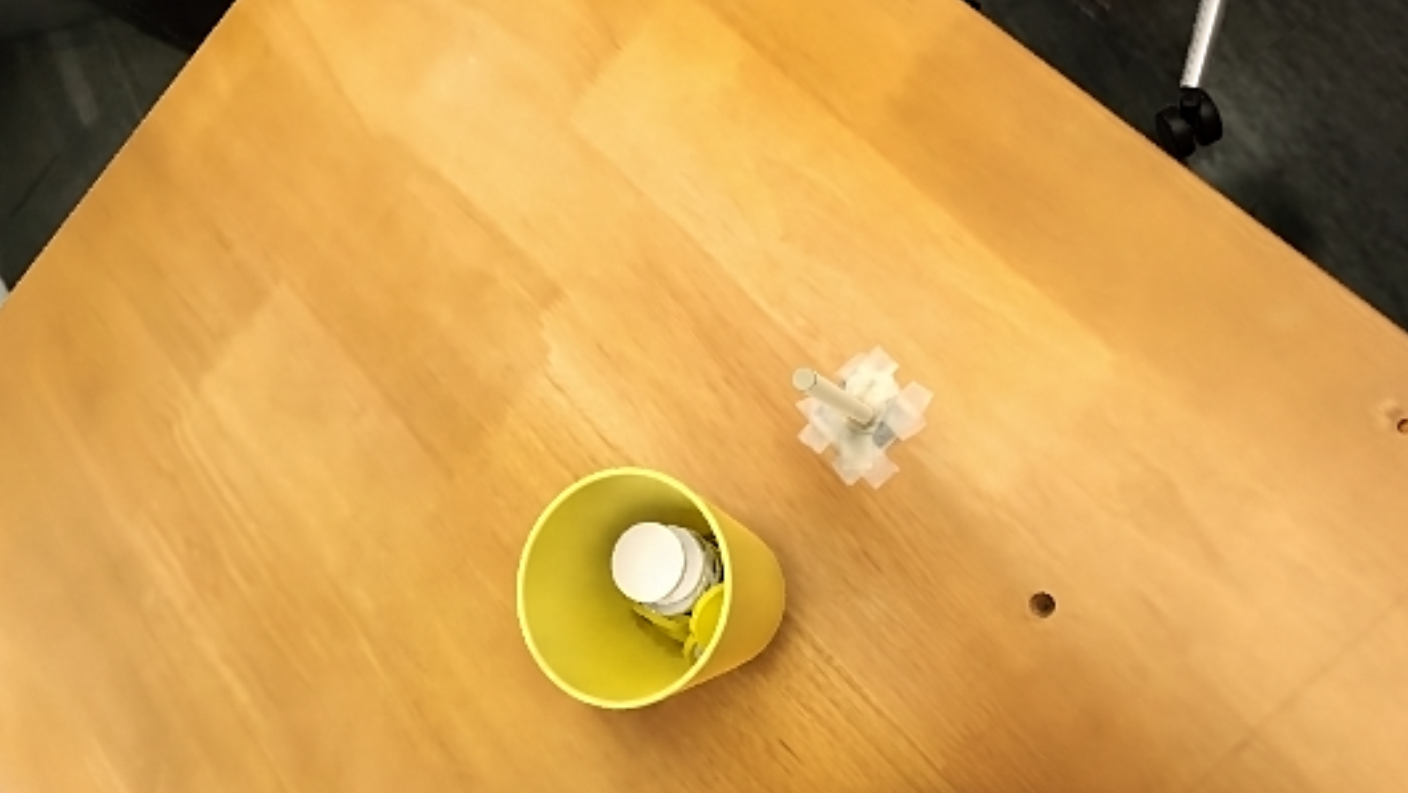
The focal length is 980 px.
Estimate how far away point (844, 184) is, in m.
0.397
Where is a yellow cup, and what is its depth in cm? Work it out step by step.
Location: (579, 550)
Edge pixels: (522, 633), (750, 532)
Apparent size = √((750 - 522)² + (633 - 532)²) = 249 px
Real size ≈ 8.3 cm
Depth = focal length · real size / apparent size = 980 · 8.3 / 249 = 32.7 cm
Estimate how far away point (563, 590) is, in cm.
34.2
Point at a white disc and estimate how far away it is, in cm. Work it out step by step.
Location: (656, 576)
Edge pixels: (649, 523), (649, 602)
Apparent size = 602 - 523 = 79 px
Real size ≈ 2.8 cm
Depth = focal length · real size / apparent size = 980 · 2.8 / 79 = 34.7 cm
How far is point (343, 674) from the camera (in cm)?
44.4
